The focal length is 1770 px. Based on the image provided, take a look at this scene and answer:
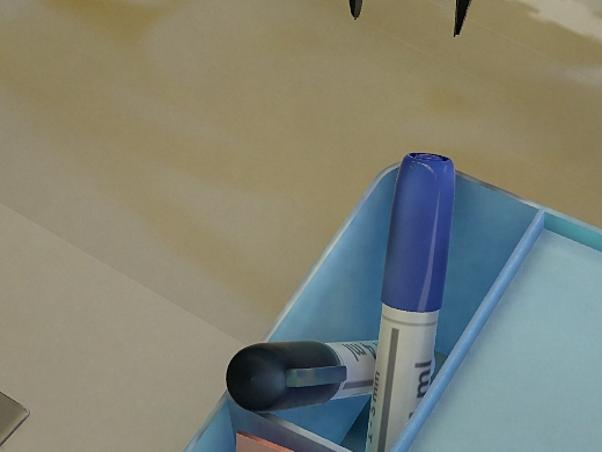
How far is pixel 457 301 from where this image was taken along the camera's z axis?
55.6 cm

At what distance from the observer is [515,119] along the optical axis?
2.130 feet

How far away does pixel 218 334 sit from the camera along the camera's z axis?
0.599 m

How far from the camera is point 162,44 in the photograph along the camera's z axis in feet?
2.235

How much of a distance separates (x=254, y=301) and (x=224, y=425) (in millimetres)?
138

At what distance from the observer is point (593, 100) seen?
2.143 ft

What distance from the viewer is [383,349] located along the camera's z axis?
0.507 meters

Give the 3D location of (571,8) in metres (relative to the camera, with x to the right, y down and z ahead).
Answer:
(0.105, -0.085, 0.682)

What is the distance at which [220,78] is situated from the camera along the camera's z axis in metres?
0.669

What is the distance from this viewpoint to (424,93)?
2.164 feet

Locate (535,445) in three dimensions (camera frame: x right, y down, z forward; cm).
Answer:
(6.1, 5.8, 46.1)

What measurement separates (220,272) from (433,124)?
10.0 centimetres

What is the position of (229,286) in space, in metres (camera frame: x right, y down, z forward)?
(-0.024, 0.021, 0.610)

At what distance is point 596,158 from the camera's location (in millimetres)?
636
